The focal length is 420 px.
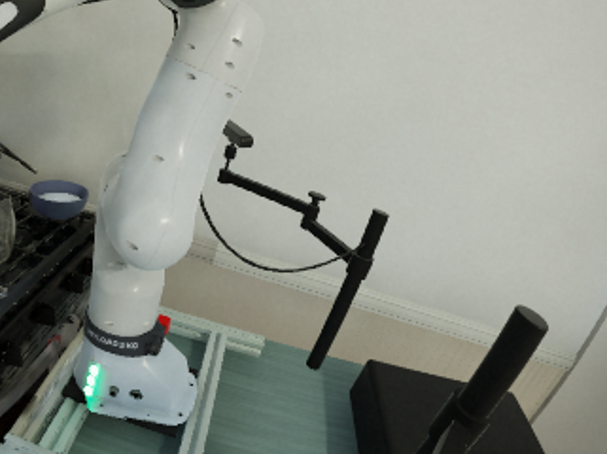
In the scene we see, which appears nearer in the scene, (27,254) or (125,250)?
(125,250)

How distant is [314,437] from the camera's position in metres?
0.754

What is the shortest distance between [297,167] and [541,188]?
2.533ft

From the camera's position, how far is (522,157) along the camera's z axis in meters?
1.160

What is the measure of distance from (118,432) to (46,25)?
1.107 metres

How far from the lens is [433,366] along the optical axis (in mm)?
1394

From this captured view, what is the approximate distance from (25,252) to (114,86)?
1.755ft

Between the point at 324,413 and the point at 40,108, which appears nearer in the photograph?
the point at 324,413

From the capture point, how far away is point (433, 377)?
0.899 meters

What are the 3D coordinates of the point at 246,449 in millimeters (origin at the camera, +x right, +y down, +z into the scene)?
(-84, 390, 668)

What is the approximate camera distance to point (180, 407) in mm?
638

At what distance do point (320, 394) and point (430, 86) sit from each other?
32.65 inches

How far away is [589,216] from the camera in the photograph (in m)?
1.228

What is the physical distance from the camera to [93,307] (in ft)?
1.810

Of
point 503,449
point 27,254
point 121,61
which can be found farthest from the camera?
point 121,61

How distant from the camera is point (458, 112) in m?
1.114

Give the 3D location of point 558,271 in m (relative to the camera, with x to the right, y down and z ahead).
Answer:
(0.898, 0.132, 1.292)
